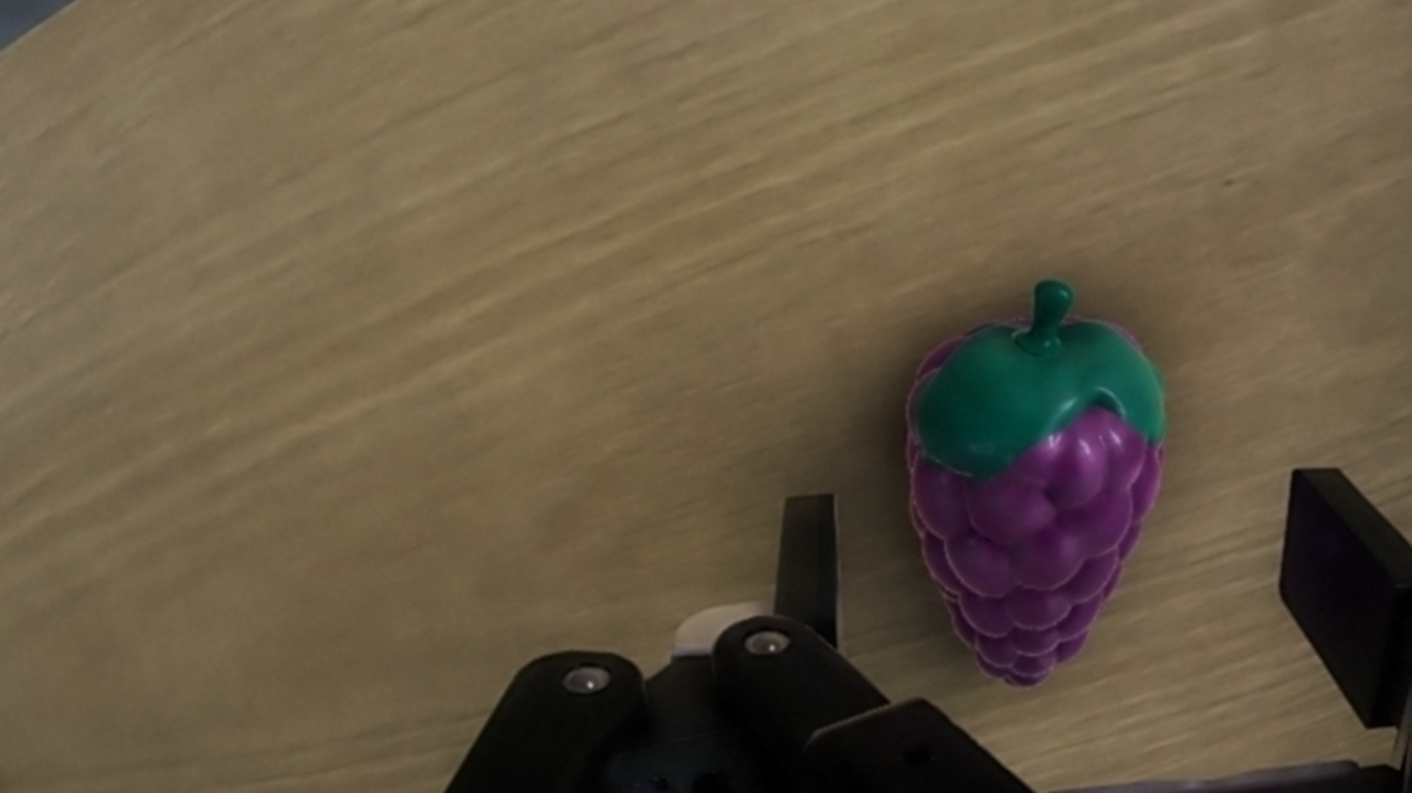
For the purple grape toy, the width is 4.4 cm.
